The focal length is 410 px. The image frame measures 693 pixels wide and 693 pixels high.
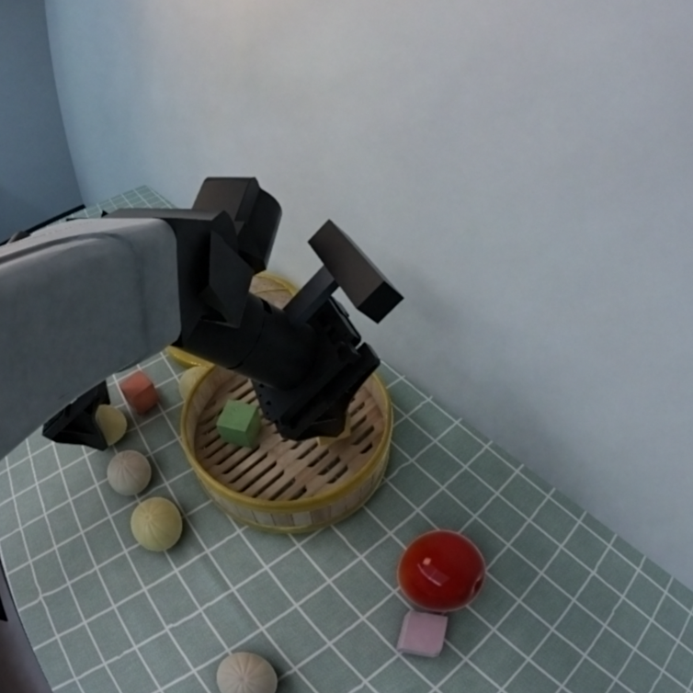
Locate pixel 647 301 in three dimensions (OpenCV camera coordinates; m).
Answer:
(0.223, -0.033, 0.249)

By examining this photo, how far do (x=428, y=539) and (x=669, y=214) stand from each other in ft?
1.005

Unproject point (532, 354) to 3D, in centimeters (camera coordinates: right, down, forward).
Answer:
(17.4, 0.7, 36.0)

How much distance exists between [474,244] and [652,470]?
0.271 meters

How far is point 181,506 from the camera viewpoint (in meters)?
0.391

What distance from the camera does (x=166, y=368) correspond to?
53.5cm

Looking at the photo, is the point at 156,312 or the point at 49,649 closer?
the point at 156,312

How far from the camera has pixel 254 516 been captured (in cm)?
35.8

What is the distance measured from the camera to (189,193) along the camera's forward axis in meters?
0.813

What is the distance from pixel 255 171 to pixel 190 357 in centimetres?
29.0

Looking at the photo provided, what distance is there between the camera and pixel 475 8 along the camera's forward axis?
23.1cm

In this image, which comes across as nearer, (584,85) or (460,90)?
(584,85)

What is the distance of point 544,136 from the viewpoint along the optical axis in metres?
0.253

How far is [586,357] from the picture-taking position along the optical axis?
314 mm

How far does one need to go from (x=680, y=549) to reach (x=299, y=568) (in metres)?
0.395

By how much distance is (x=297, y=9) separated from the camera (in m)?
0.352

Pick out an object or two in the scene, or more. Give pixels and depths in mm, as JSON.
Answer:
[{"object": "red apple", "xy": [434, 584], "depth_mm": 281}, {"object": "orange cube", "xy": [144, 399], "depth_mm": 469}, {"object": "white bun", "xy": [130, 475], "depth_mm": 380}, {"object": "pink cube", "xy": [415, 628], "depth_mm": 283}, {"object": "yellow bun", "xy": [162, 532], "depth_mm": 339}, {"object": "bamboo steamer basket", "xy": [210, 393], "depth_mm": 466}]

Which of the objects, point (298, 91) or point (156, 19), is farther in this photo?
point (156, 19)
